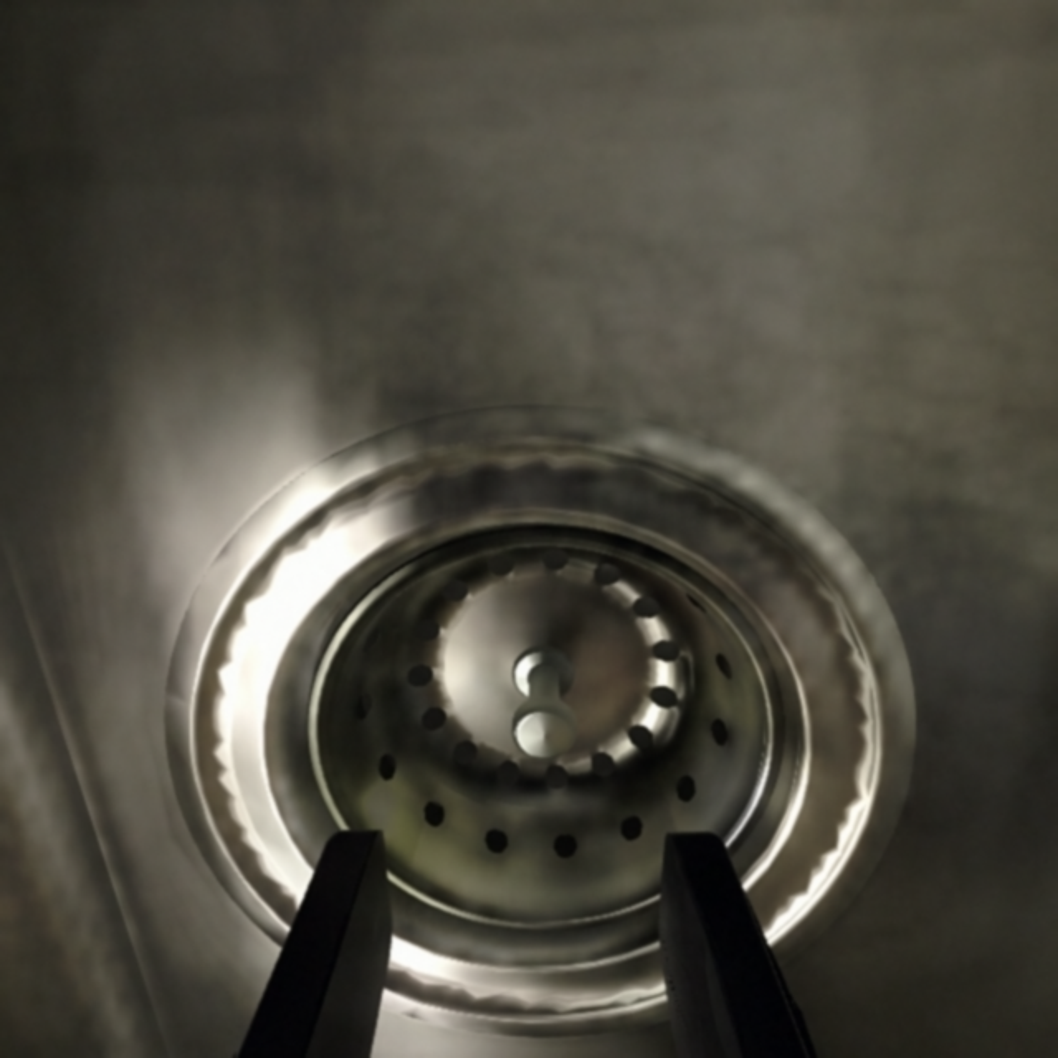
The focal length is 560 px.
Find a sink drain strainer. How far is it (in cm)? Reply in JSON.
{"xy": [556, 680], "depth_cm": 11.8}
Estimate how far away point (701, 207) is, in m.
0.067
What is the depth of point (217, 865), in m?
0.099
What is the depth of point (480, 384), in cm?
7.4
